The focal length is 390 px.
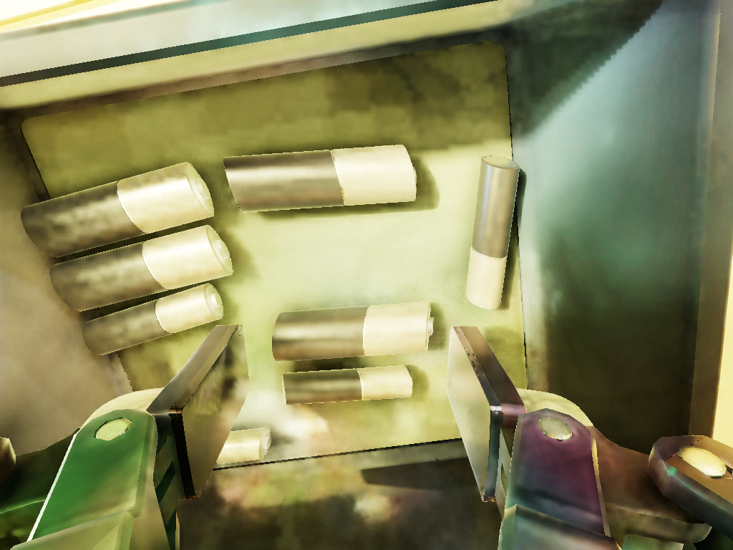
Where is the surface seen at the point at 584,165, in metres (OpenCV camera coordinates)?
(0.052, -0.026, 0.094)

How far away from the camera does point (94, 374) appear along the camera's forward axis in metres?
0.127

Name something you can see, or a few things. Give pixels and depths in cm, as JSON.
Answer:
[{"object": "large battery", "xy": [371, 335], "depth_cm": 11.7}, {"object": "small battery", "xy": [497, 191], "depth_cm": 10.7}]

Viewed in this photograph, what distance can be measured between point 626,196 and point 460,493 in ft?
0.350

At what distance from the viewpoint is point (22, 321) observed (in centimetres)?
10.7

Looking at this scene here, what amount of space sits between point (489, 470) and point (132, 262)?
10.5 centimetres

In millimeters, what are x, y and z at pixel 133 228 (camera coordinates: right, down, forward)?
(-65, -13, 110)

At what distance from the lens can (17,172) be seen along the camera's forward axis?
11.2 cm

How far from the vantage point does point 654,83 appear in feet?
0.240

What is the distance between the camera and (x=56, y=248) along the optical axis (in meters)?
0.111

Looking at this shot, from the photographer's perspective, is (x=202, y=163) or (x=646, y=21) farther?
(x=202, y=163)

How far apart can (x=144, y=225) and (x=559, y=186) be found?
11.3 cm

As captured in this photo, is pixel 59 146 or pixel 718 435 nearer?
pixel 59 146

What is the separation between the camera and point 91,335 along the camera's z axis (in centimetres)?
12.2

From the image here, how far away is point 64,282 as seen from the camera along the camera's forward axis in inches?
4.46

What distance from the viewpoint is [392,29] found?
7.8 cm

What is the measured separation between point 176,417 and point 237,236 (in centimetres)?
6.3

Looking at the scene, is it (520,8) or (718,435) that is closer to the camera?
(520,8)
